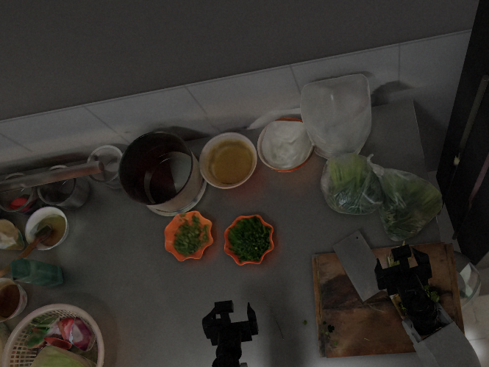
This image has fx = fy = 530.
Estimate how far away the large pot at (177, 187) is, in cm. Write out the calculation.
Real size ≈ 27.3 cm
Edge pixels: (130, 143), (194, 206)
Size in the image = sqrt((194 - 130)^2 + (206 - 143)^2) = 90 px
Distance from the camera = focal length * real size / size in the image = 530 * 27.3 / 90 = 160.8 cm
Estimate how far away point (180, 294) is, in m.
1.656
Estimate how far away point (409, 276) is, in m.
1.244
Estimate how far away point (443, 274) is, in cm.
154.4
